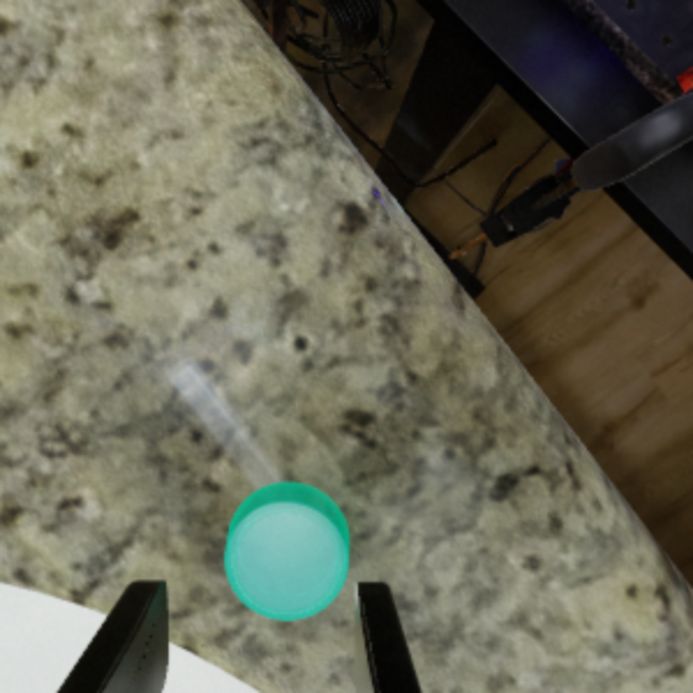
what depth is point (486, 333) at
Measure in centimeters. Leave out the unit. 10.6
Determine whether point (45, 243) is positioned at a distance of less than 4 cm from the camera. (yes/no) no
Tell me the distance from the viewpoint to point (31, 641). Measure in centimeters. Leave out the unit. 24.7
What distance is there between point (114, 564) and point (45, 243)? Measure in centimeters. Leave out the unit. 8.6
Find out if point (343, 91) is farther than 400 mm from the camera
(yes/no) yes
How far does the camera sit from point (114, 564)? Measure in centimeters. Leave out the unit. 9.9
